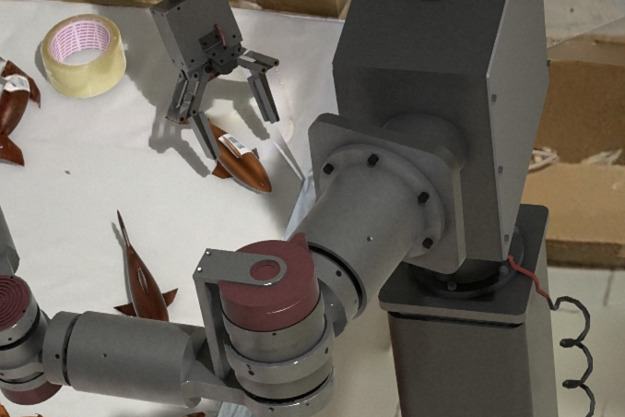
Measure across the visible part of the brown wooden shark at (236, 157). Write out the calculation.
True size ≈ 4.9 cm
Opposite edges: (224, 178), (245, 145)
Size in the image = √((245 − 224)² + (178 − 145)²) = 39 px
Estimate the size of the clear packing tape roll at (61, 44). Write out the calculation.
True size ≈ 10.3 cm
Opposite edges: (44, 65), (122, 46)
Size in the image = √((122 − 44)² + (65 − 46)²) = 80 px
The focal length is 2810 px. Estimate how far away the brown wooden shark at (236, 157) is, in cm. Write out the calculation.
Distance from the camera = focal length × true size ÷ size in the image = 2810 × 4.9 ÷ 39 = 353.1 cm
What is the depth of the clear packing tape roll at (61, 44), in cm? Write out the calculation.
Distance from the camera = focal length × true size ÷ size in the image = 2810 × 10.3 ÷ 80 = 361.8 cm
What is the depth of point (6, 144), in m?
3.556
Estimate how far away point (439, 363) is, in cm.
323.6
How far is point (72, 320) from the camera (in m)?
2.818
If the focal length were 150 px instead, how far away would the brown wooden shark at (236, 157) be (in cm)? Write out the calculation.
Distance from the camera = focal length × true size ÷ size in the image = 150 × 4.9 ÷ 39 = 18.8 cm
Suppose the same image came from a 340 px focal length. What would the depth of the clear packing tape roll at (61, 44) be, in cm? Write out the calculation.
Distance from the camera = focal length × true size ÷ size in the image = 340 × 10.3 ÷ 80 = 43.8 cm
